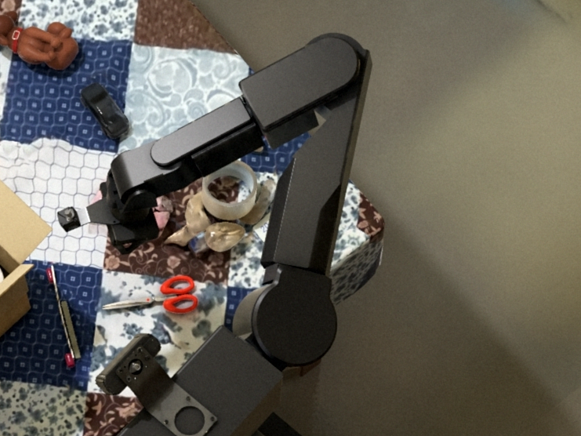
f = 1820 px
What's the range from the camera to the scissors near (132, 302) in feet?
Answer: 9.4 feet
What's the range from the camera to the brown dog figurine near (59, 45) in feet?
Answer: 9.8 feet
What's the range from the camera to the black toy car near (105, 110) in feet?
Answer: 9.7 feet
